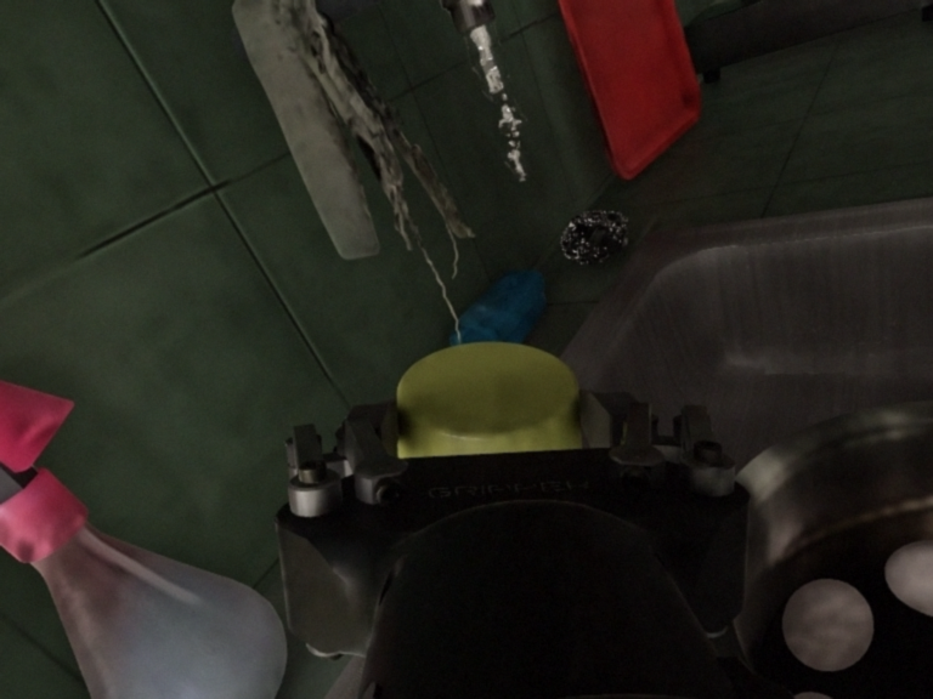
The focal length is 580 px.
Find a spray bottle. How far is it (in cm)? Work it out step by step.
Location: (185, 635)
Endpoints: (51, 594), (279, 685)
Size in pixels = sqrt((279 - 51)^2 + (685 - 594)^2) = 245 px
True size ≈ 10.9 cm
Distance from the camera = focal length * true size / size in pixels = 580 * 10.9 / 245 = 25.8 cm
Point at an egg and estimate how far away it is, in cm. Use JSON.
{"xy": [831, 626], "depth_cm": 31.2}
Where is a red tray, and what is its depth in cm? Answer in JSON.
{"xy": [640, 120], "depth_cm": 76.3}
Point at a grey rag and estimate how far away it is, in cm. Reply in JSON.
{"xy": [320, 140], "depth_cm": 32.8}
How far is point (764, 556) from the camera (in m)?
0.329
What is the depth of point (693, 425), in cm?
13.1
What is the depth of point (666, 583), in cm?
7.6
